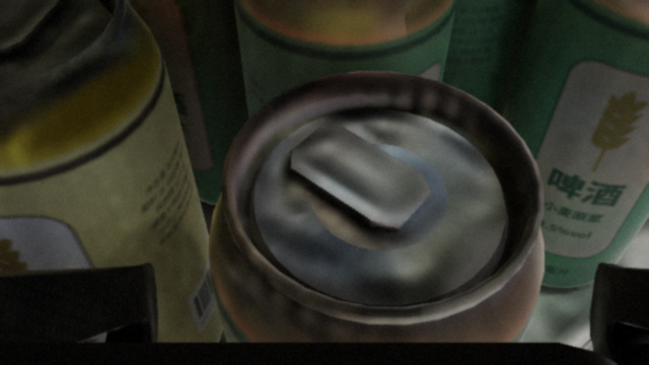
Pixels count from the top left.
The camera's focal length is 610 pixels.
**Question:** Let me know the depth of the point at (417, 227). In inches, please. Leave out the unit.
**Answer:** 4.1

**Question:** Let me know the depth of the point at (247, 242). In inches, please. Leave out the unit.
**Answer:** 3.8

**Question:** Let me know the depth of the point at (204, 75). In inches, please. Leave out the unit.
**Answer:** 8.9

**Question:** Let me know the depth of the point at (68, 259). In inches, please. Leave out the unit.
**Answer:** 6.1

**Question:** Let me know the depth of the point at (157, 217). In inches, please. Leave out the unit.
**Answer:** 6.5

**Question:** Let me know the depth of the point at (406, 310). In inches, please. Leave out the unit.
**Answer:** 3.5

